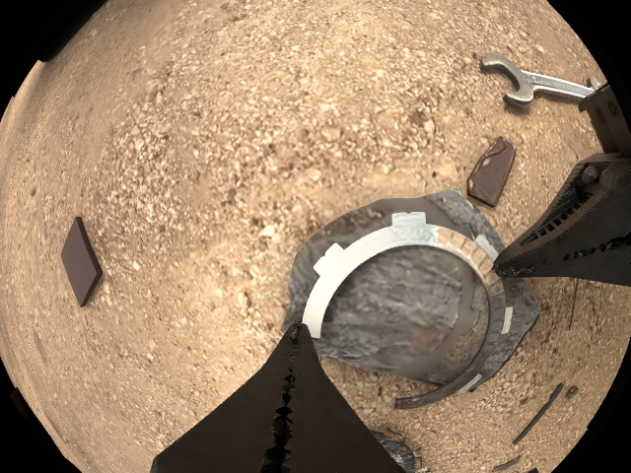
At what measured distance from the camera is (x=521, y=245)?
80 millimetres

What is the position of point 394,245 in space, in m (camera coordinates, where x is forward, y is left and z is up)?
(0.101, -0.035, -0.004)

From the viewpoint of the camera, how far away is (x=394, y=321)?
108mm

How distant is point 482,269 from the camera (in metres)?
0.093

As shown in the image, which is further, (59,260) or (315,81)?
(59,260)

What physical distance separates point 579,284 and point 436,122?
18.8 centimetres

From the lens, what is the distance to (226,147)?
0.143 metres

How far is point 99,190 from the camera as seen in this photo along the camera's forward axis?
159 mm

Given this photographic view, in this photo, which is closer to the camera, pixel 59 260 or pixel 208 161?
pixel 208 161

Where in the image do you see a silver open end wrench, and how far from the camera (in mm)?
(527, 81), 104 mm

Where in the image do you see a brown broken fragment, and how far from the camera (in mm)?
(486, 191), 119 mm

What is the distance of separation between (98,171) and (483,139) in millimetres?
331

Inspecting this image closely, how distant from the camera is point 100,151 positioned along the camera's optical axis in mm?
160

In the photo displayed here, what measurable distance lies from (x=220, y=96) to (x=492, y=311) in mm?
219

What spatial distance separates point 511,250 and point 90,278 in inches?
12.50

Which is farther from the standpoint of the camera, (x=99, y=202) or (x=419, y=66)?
(x=99, y=202)

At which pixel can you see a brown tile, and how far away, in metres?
(84, 262), 0.155 metres

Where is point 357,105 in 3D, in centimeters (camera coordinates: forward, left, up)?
(13.3, -2.6, 8.2)

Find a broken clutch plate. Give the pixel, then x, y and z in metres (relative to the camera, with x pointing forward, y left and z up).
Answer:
(467, 248), at (0.094, -0.070, -0.006)

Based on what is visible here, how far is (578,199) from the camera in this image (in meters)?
0.064

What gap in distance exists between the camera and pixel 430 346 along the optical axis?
0.105 meters
